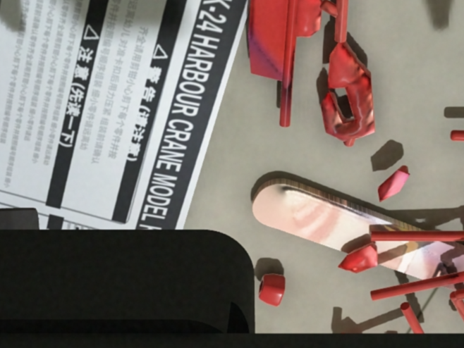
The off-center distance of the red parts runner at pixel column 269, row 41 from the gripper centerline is 0.1 cm to the left.
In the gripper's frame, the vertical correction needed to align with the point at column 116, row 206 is 1.2 cm down.
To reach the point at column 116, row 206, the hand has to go left.
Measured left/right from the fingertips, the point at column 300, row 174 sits 0.7 cm to the right.
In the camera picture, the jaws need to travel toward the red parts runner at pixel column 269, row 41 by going up.
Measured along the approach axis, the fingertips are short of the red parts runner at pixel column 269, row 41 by 3.7 cm.
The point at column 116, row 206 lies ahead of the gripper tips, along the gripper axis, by 4.9 cm.
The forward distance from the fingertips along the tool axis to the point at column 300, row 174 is 5.0 cm.
